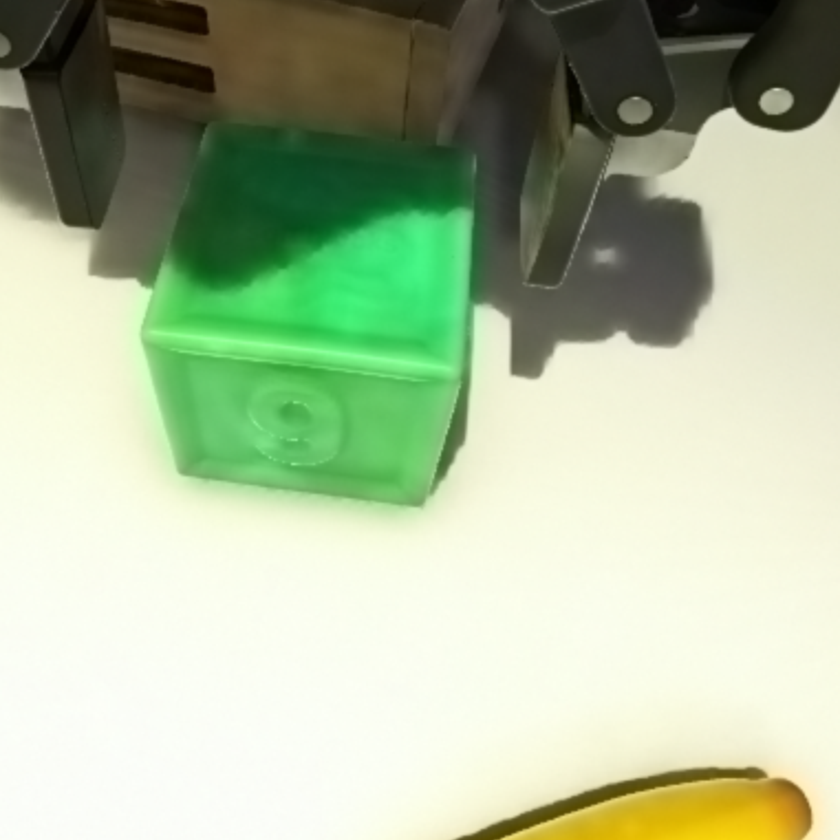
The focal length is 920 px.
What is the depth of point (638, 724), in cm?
17.0
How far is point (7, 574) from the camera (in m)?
0.186
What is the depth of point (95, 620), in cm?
18.1
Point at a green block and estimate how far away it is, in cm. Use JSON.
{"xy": [276, 300], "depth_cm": 15.7}
